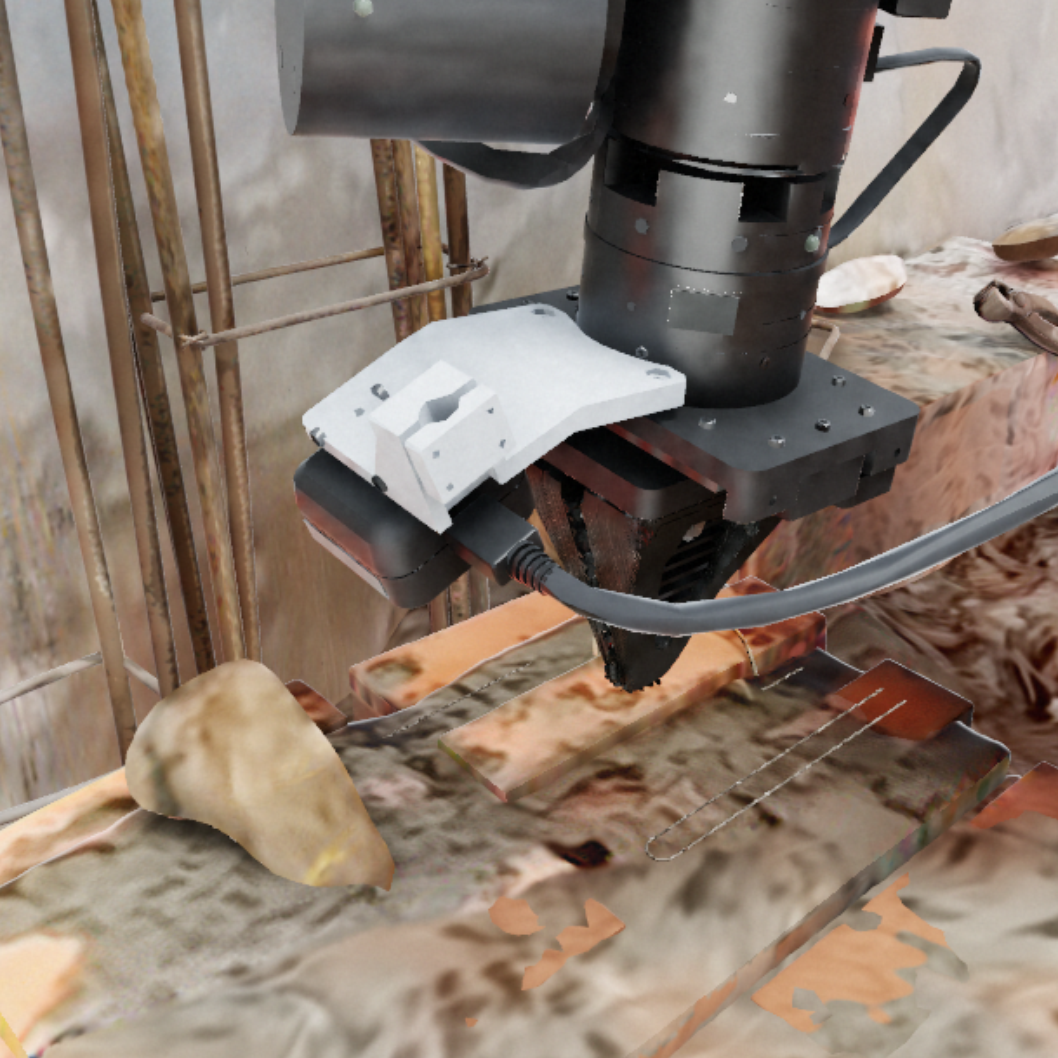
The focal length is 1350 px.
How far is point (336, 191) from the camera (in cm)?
64.4
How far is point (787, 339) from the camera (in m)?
0.313
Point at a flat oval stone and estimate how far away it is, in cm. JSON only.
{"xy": [1051, 238], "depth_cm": 92.5}
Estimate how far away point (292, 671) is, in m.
0.724
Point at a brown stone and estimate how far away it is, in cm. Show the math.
Position in the image: (226, 773)
Opposite edges: (244, 847), (309, 717)
Apparent size = √((309 - 244)² + (847 - 717)²) = 145 px
Real size ≈ 4.3 cm
Distance = focal length · real size / apparent size = 1350 · 4.3 / 145 = 40.0 cm
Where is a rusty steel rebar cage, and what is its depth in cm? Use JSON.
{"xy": [464, 275], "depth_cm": 58.1}
